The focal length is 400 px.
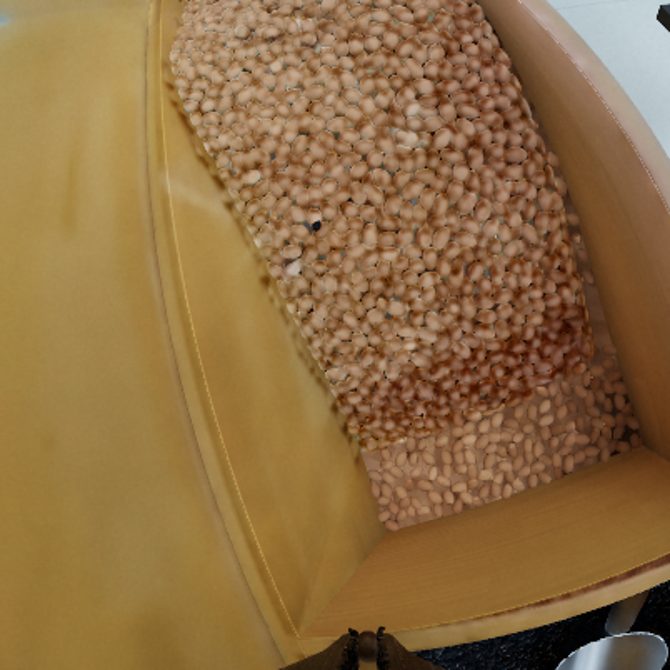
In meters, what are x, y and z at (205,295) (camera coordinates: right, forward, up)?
(-0.077, 0.231, 0.024)

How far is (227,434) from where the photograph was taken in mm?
202

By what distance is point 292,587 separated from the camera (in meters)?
0.190

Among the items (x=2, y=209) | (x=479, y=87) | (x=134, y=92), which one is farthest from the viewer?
(x=134, y=92)

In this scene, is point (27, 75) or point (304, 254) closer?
point (27, 75)

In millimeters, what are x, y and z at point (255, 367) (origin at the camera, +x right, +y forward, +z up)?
(-51, 251, -20)

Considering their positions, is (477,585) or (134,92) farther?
(134,92)

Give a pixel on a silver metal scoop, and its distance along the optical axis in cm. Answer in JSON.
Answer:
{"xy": [635, 649], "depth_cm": 18.9}

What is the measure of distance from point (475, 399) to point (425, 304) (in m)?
0.087

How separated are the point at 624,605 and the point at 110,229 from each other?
393 mm

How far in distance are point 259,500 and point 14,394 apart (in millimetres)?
136

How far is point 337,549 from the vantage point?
0.807 ft

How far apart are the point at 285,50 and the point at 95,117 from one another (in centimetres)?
14.7

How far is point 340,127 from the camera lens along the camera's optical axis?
0.252m

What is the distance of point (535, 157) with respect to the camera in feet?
0.758

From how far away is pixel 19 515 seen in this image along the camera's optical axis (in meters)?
0.102

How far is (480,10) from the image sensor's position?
0.199m

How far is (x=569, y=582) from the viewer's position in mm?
129
